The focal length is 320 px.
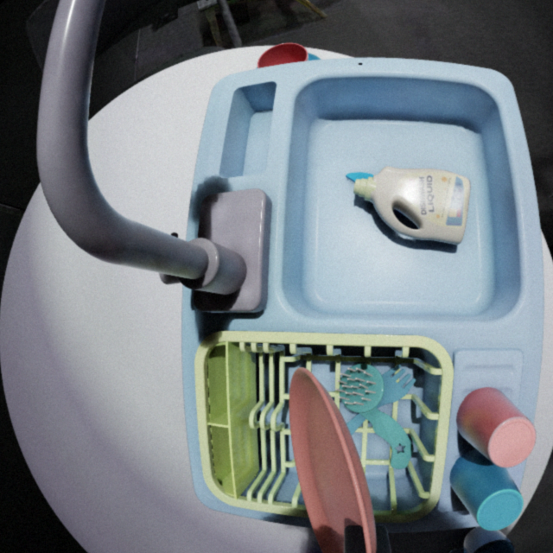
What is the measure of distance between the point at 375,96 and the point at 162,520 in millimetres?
557

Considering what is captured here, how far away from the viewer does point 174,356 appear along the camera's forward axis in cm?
34.9

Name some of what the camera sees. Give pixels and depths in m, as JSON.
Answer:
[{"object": "grey faucet", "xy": [236, 219], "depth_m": 0.218}, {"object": "turquoise cup", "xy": [483, 499], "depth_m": 0.116}, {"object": "pink plate", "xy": [329, 505], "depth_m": 0.115}, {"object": "teal brush", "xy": [355, 396], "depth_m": 0.235}, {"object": "yellow dish rack", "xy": [219, 450], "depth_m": 0.229}, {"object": "reddish cup", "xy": [492, 435], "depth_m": 0.120}]

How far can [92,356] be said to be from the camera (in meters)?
0.39

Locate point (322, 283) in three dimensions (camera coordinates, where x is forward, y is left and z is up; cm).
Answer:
(27.1, -3.9, -0.6)

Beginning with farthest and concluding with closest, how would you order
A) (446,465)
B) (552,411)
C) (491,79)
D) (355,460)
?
(552,411)
(491,79)
(446,465)
(355,460)

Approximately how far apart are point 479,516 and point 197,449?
0.21 meters

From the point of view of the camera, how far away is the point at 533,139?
3.850 feet

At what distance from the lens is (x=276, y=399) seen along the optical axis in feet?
0.89

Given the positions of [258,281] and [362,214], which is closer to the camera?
[258,281]

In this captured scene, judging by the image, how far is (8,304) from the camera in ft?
1.55

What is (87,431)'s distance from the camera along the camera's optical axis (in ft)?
1.25

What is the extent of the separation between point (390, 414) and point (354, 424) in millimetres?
33

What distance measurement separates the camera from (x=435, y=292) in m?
0.24

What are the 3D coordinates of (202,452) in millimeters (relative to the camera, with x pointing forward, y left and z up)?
(216, 62, -130)

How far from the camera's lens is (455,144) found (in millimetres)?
253

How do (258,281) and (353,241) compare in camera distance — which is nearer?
(258,281)

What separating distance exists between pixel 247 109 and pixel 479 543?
49.6cm
